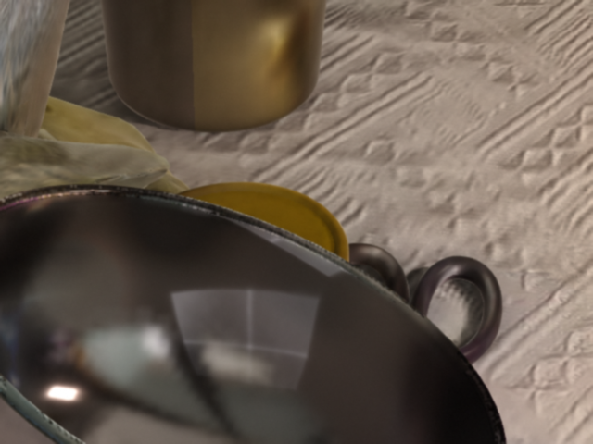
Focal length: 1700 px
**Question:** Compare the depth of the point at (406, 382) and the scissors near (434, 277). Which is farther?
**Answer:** scissors near (434, 277)

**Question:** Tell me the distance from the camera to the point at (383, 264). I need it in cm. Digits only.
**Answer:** 51.8

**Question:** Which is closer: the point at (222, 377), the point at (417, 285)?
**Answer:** point at (222, 377)

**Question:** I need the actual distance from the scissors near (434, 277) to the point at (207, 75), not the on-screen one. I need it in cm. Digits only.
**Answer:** 11.0

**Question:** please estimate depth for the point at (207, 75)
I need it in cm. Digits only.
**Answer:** 56.3

